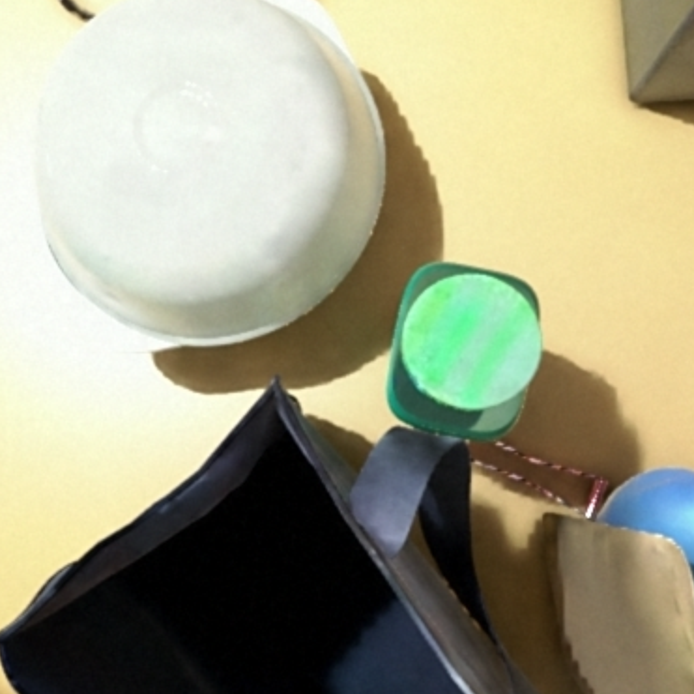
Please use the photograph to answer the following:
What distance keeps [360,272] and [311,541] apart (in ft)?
0.593

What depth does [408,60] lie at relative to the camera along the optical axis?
0.552 meters

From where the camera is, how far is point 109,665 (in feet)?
1.098

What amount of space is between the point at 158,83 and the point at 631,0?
0.313 meters

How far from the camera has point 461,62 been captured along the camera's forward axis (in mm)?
549

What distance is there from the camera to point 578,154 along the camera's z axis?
539 millimetres

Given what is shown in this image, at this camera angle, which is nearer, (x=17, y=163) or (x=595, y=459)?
(x=595, y=459)

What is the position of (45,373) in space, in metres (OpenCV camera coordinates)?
(-0.206, 0.018, 0.548)

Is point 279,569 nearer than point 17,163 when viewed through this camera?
Yes

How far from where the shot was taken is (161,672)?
1.204 feet

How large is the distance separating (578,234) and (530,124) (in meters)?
0.082

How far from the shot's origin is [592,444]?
0.522 meters

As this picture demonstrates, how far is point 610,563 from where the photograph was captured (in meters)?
0.377

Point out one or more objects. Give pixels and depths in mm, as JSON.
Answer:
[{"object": "white casserole", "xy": [113, 333], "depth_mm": 459}, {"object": "navy tote bag", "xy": [268, 575], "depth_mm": 523}, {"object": "white domed lid", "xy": [187, 229], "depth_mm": 400}, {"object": "brown flat sheet", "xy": [608, 610], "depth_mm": 388}]

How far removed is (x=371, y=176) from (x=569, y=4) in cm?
22.1

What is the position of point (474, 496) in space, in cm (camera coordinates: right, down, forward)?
(8.3, 9.7, 52.3)

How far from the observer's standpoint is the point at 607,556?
0.382 m

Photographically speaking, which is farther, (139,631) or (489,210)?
(489,210)
